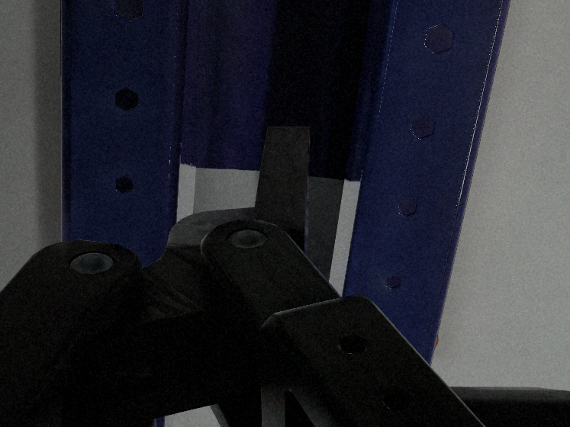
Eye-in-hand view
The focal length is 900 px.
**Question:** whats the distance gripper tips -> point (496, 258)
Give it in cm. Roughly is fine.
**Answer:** 16

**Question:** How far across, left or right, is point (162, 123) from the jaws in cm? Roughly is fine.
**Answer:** left by 6

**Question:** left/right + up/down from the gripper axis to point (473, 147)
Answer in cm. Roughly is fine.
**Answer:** right by 2, then down by 4

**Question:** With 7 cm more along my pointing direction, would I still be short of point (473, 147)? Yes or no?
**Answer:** Yes

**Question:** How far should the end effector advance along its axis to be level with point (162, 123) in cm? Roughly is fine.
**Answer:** 5

